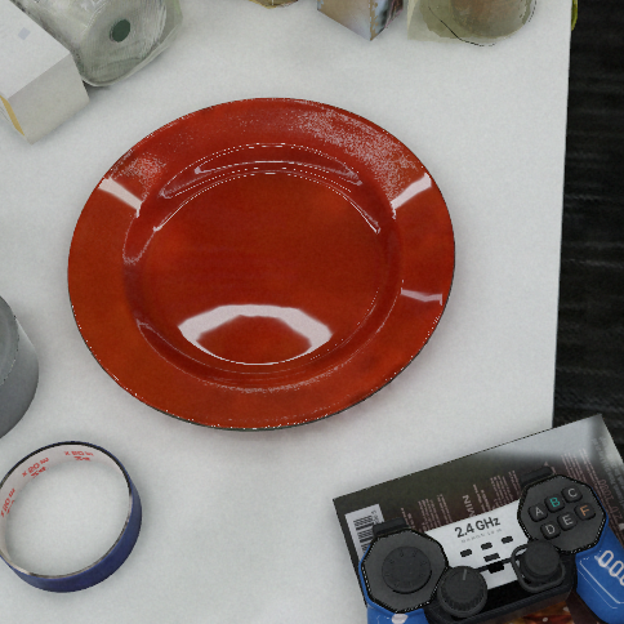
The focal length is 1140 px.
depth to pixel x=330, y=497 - 70.2 cm
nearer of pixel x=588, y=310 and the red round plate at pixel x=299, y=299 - the red round plate at pixel x=299, y=299
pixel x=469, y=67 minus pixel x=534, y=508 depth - 22.1 cm
